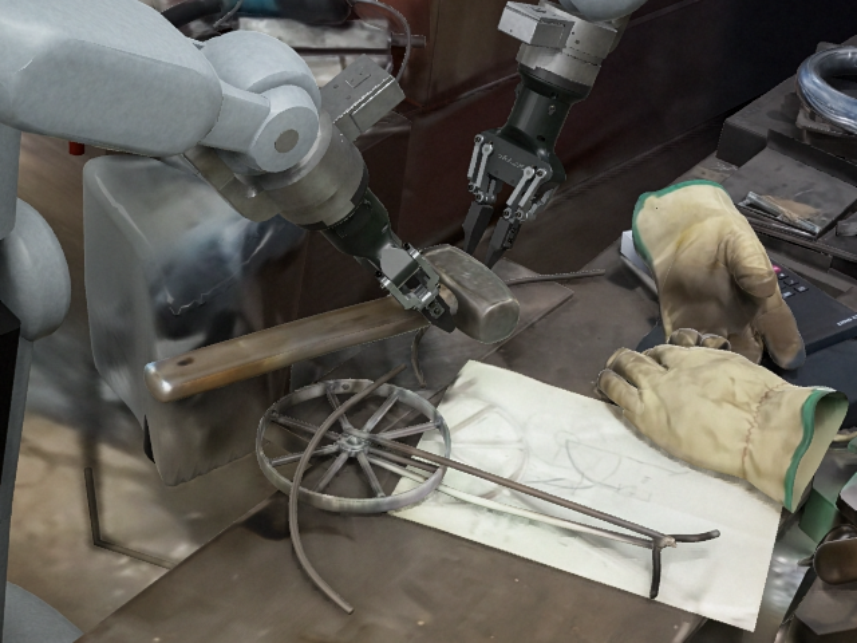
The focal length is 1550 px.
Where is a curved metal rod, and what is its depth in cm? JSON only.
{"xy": [293, 511], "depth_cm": 118.1}
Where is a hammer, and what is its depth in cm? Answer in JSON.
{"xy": [235, 362], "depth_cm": 116.8}
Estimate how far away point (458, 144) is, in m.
3.054
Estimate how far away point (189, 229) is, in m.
2.467
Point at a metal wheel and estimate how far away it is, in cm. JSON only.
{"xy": [356, 448], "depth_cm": 125.3}
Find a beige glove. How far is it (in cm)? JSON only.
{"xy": [718, 294], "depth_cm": 139.8}
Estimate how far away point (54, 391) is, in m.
2.767
